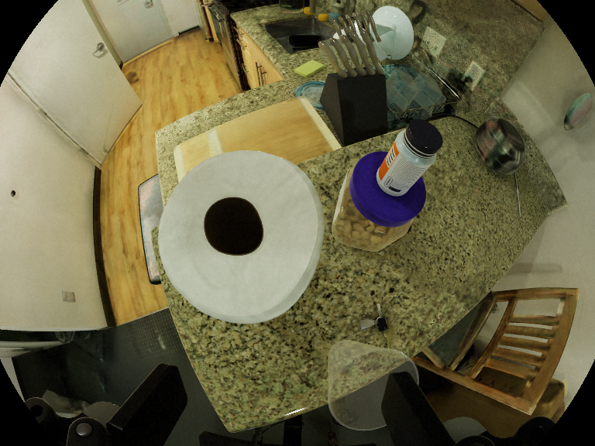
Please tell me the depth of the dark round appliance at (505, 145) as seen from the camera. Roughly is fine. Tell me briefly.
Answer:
I'd estimate 41 cm.
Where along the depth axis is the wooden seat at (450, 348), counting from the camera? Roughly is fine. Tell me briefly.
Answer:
Its depth is about 64 cm.
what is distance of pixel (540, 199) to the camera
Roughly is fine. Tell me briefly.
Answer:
Its depth is about 48 cm.
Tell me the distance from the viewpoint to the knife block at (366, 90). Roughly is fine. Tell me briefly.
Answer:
I'd say 54 cm.
